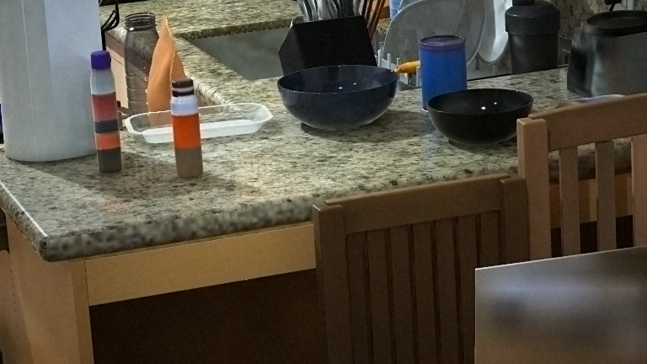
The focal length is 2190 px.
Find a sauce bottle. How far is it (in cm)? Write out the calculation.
Position in the image: (109, 101)
Edges: (99, 50), (110, 172)
Size in pixels = √((110 − 99)² + (172 − 50)²) = 122 px
True size ≈ 17.9 cm
Depth = focal length × true size ÷ size in pixels = 2190 × 17.9 ÷ 122 = 321.3 cm
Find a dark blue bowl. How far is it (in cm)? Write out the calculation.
Position in the image: (322, 94)
Edges: (282, 101), (395, 93)
Size in pixels = √((395 − 282)² + (101 − 93)²) = 113 px
True size ≈ 17.4 cm
Depth = focal length × true size ÷ size in pixels = 2190 × 17.4 ÷ 113 = 337.2 cm
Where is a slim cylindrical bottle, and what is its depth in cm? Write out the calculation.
Position in the image: (185, 159)
Edges: (182, 78), (190, 177)
Size in pixels = √((190 − 182)² + (177 − 78)²) = 99 px
True size ≈ 14.3 cm
Depth = focal length × true size ÷ size in pixels = 2190 × 14.3 ÷ 99 = 316.3 cm
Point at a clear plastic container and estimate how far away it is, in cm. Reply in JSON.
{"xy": [238, 121], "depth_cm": 341.6}
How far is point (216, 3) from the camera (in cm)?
495.1
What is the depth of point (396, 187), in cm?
303.7
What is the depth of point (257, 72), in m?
4.751
